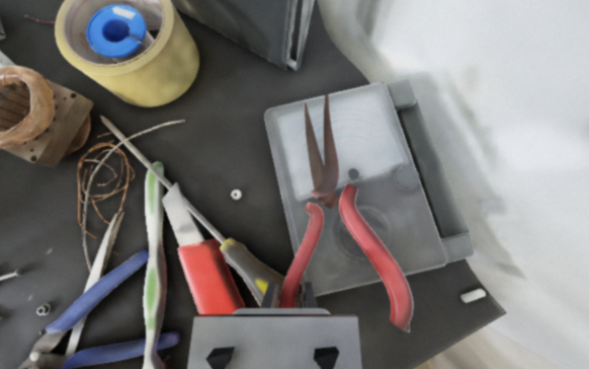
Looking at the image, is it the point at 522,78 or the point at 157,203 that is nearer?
the point at 522,78

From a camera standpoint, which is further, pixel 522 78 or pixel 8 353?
pixel 8 353

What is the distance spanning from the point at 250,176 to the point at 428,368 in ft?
3.492

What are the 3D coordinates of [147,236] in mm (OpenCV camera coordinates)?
(-137, 48, 206)

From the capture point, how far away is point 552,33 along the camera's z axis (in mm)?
122

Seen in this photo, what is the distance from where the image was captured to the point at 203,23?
236mm

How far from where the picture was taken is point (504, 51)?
0.145 metres

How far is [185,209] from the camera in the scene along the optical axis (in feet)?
0.645

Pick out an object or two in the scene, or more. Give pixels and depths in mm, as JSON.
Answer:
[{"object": "copper stator", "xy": [44, 120], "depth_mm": 180}, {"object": "blue handled pliers", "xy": [93, 355], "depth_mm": 184}, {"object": "yellow black screwdriver", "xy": [252, 266], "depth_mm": 181}, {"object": "red handled pliers", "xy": [381, 263], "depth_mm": 127}, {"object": "red box cutter knife", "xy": [205, 260], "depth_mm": 188}]

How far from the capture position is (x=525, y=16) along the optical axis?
0.421ft

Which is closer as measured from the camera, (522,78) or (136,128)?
(522,78)

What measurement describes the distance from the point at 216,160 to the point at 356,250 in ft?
0.498

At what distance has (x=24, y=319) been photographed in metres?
0.197

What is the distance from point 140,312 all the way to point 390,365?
0.222 meters

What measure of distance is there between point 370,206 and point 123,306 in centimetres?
23.2

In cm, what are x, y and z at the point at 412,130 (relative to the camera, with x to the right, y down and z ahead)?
(10.2, -4.7, 19.1)

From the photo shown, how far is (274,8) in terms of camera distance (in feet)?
0.613

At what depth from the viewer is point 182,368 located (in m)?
0.190
